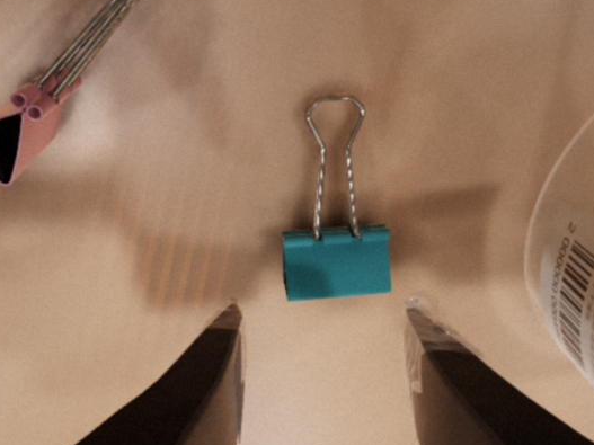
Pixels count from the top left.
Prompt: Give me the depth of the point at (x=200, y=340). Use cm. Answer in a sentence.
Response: The distance from the camera to the point at (x=200, y=340) is 9.2 cm.

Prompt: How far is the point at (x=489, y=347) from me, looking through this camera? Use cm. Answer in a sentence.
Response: The point at (x=489, y=347) lies at roughly 15.7 cm from the camera.

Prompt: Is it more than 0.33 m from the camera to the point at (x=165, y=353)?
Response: No

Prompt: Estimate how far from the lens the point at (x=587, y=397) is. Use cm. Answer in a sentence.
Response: The point at (x=587, y=397) sits 17.2 cm from the camera.

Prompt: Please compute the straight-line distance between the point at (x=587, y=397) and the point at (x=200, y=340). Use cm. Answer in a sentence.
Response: The point at (x=200, y=340) lies at a distance from the point at (x=587, y=397) of about 14.2 cm.

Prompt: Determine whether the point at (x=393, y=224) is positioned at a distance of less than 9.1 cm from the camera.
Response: No

